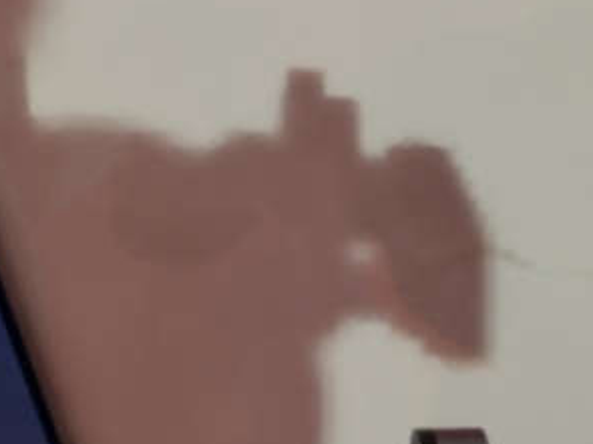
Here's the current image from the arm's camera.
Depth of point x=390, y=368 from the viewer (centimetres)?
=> 25.3 centimetres
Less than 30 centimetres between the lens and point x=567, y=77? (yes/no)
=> yes
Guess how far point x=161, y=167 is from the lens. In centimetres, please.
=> 25.6 centimetres
